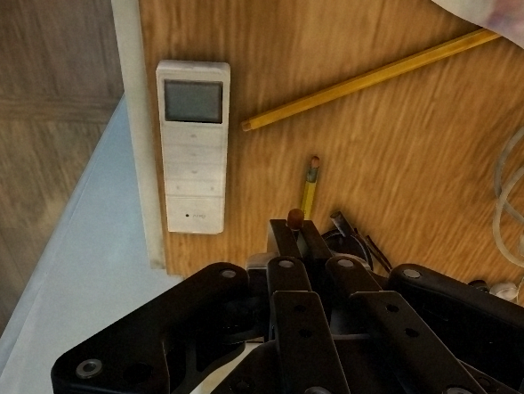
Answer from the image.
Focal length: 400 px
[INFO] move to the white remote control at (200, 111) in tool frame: Left 4cm / up 4cm / forward 10cm.
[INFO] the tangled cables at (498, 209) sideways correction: Right 16cm.
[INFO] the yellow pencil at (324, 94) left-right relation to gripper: Right.
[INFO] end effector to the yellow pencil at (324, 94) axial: 10cm.
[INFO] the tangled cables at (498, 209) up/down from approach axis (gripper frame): Down 2cm.
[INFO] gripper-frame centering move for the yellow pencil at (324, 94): Right 4cm / up 5cm.
